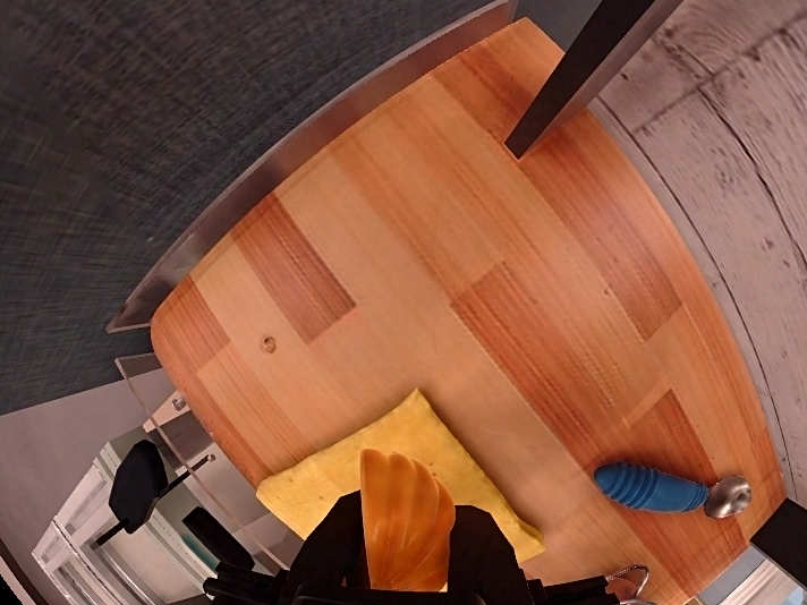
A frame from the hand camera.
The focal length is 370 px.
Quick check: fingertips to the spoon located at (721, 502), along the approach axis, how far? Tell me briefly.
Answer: 4.9 cm or so.
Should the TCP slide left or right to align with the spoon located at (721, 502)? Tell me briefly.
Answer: Right, no doubt.
